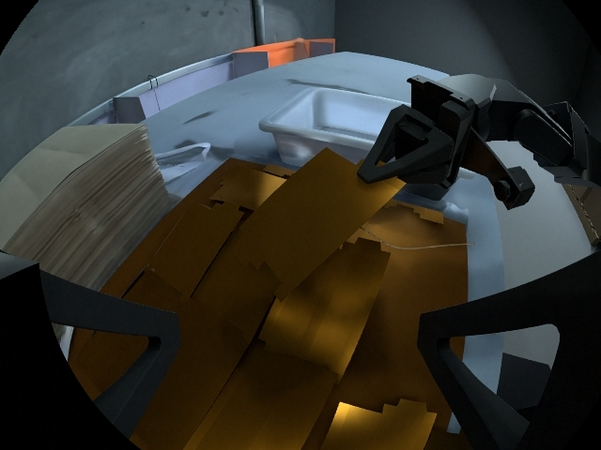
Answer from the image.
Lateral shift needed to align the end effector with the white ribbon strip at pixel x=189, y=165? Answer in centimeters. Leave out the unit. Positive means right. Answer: -21.2
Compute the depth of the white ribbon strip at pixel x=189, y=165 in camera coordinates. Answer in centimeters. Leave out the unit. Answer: 41.1
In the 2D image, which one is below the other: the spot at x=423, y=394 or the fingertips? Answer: the spot at x=423, y=394
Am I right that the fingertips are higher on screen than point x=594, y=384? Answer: yes
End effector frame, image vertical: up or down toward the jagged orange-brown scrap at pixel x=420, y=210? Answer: up
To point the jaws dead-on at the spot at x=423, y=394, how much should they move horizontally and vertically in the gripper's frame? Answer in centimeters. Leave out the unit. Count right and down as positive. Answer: (+11.1, +10.5)
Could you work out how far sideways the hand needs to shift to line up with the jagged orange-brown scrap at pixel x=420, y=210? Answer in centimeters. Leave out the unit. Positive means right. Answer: +17.1
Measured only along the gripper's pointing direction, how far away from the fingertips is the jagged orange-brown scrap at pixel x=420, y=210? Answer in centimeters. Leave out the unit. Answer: 22.4
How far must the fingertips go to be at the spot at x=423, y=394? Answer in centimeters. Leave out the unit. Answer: 17.4
